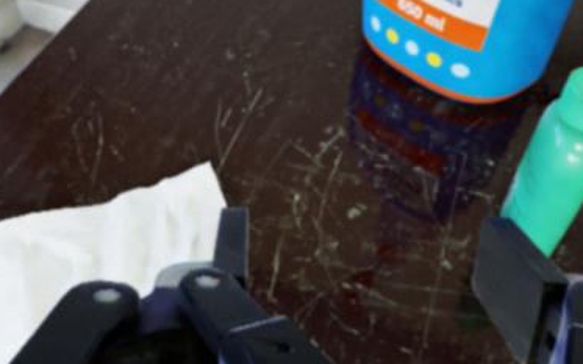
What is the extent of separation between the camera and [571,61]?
403 mm

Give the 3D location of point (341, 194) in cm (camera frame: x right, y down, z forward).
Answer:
(2.6, 0.7, 33.4)

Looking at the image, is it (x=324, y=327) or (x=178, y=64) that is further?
(x=178, y=64)

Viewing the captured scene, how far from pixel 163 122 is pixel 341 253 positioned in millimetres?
133

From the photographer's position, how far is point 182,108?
37.2 centimetres

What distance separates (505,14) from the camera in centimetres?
32.0

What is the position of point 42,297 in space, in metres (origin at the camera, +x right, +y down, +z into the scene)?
(-0.116, 0.054, 0.284)

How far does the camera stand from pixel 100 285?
11.6 centimetres

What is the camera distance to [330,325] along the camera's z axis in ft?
0.94

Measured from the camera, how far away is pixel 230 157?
0.35m

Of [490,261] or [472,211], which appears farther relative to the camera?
[472,211]

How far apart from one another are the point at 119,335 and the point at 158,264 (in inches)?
7.70

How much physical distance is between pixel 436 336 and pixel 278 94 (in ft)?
0.56

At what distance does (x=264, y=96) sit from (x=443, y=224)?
13.1cm

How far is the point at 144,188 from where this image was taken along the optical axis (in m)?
0.33

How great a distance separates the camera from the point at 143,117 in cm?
36.6

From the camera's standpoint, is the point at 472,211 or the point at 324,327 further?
the point at 472,211

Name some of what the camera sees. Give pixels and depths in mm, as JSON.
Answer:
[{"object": "small green bottle", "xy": [560, 189], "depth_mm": 264}]
